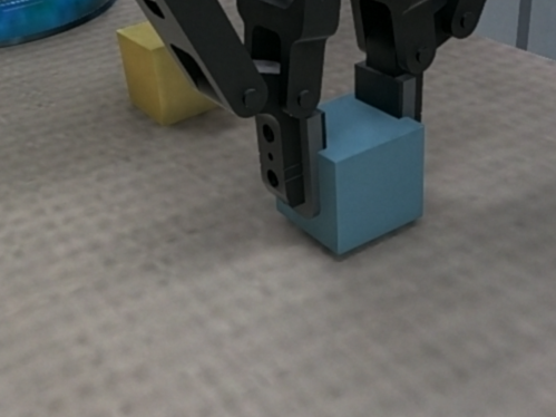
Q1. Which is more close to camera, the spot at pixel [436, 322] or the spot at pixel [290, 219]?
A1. the spot at pixel [436, 322]

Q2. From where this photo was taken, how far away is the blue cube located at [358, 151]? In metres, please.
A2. about 0.240 m

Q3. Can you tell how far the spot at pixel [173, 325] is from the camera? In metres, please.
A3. about 0.236 m

